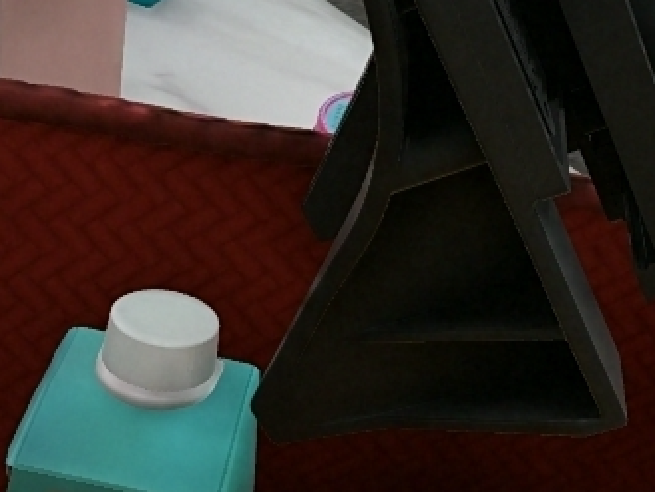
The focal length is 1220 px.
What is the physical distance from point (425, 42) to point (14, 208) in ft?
0.62

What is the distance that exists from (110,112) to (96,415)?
0.09 meters

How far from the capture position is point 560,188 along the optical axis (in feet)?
0.64

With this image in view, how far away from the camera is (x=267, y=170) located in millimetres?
355

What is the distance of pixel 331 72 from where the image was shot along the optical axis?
785 mm

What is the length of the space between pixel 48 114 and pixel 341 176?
8.8 centimetres

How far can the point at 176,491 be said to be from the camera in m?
0.29

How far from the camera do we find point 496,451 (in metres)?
0.40

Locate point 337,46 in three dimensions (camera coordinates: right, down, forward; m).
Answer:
(0.007, -0.134, 0.821)

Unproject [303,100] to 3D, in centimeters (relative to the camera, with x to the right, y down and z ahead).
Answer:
(-1.4, -8.9, 74.6)

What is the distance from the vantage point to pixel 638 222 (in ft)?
0.81

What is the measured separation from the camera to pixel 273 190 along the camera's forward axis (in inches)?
14.09

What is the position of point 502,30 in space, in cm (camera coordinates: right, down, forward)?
(2.6, -3.2, 18.1)

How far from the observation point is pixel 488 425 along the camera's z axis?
23.5 cm

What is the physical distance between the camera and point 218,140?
1.138 feet

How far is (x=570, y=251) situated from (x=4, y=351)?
21.3cm

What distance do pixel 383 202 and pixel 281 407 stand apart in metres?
0.07

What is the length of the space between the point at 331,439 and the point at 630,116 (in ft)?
0.68
